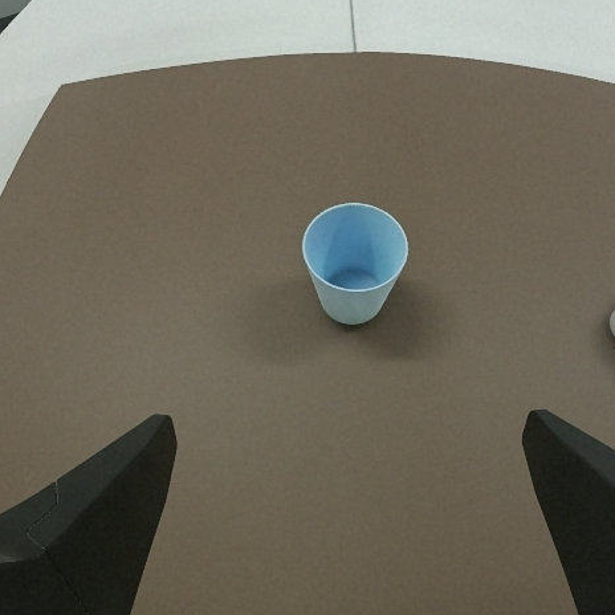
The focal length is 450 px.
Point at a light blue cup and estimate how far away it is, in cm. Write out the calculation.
Position in the image: (366, 237)
Opposite edges: (323, 305), (377, 208)
Size in the image = sqrt((377 - 323)^2 + (305 - 208)^2) = 111 px
Physical size ≈ 8.7 cm
Depth = focal length * physical size / size in the image = 450 * 8.7 / 111 = 35.3 cm
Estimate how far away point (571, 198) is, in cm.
45.2
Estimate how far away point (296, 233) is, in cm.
42.6
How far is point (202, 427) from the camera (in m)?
0.338
